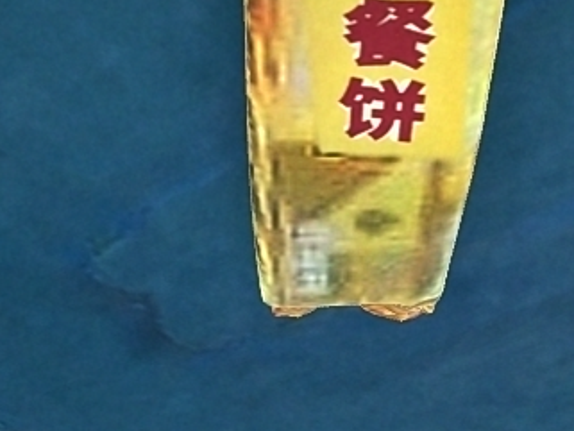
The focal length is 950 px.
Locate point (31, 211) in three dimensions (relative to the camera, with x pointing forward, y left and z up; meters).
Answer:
(0.312, 0.082, 0.001)

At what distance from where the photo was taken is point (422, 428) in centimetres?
40.0

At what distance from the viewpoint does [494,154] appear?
0.951 ft

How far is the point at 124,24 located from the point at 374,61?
80 mm

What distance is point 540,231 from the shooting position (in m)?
0.31

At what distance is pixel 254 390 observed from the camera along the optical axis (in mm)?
382

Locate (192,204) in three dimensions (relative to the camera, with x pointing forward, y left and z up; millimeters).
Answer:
(308, 30, 3)

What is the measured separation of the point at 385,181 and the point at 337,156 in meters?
0.01

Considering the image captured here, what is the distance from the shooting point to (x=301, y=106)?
0.23m

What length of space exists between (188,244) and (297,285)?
64 mm

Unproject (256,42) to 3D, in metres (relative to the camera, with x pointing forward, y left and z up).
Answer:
(0.211, 0.007, 0.038)

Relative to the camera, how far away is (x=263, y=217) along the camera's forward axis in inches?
9.93

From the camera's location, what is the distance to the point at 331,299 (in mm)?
275

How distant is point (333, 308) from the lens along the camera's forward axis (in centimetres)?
34.4

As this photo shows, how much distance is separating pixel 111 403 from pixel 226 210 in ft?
0.40

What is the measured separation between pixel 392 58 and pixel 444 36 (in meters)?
0.01

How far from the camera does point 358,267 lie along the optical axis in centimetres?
26.6

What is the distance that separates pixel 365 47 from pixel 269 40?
22 mm
